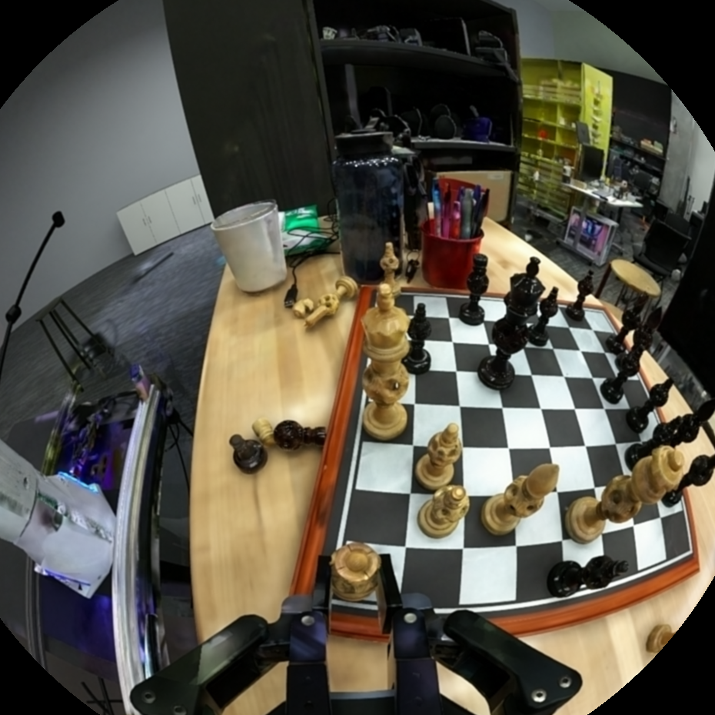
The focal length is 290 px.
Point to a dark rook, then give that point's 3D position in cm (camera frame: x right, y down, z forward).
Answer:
(476, 316), at (13.0, -4.5, 30.4)

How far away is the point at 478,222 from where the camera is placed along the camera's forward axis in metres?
0.323

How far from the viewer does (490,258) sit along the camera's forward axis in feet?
1.492

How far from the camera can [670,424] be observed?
0.133m

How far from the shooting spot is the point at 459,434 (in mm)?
222

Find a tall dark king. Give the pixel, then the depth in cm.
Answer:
(499, 369), 24.2 cm

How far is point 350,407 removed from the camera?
249 mm

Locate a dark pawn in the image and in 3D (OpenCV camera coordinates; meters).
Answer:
(598,567), at (0.137, 0.115, 0.094)

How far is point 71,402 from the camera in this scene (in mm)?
439

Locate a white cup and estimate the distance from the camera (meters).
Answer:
(267, 269), 0.398 meters

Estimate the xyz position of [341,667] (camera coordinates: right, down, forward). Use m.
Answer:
(-0.007, 0.208, 0.119)

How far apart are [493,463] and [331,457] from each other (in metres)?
0.127

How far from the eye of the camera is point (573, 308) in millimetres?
302

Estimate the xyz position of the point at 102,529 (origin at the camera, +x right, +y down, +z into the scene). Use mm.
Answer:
(-335, 227, 236)

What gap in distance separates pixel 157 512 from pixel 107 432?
20.3cm

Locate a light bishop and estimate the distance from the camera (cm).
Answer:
(519,493), 13.3 cm

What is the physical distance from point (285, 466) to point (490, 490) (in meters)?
0.167

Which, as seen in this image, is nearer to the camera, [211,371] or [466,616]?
[466,616]

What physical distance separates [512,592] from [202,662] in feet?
0.601

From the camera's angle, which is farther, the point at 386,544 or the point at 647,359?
the point at 647,359

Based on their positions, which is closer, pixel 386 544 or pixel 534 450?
pixel 386 544

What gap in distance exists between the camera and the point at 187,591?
439 millimetres
